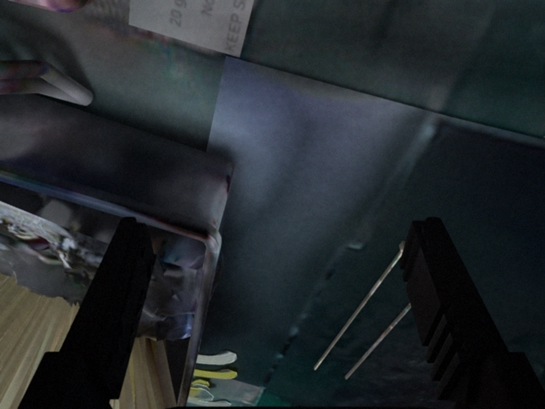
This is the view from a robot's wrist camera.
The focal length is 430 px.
Should you shift left or right to be lined up with the bent white rods?
Answer: left
What is the forward (approach-axis) distance from the jaw tips to the translucent curved strip at 198,392 in millimetres? Leave out the unit.
Answer: 99
In gripper-forward terms, how far away is the cable tie at 365,300 from the tips in millimetres? Leave out the unit.
Answer: 85
The cable tie at 365,300 — left of the gripper or not?
Answer: No.
Robot, how far are your fingertips from the yellow curved strip at 230,374 in millimetres? Leave out the unit.
Answer: 291
Which way should I jog the tool to line it up with the white curved strip at 231,358, left or right?
Answer: left
How far in the gripper's pointing direction does the white curved strip at 231,358 lie beyond the fingertips in millimetres? Leave out the unit.
Answer: 100
how much to nudge the hand left or right for the translucent curved strip at 198,392
Answer in millimetres. Leave out the unit. Count left as positive.
Answer: 69
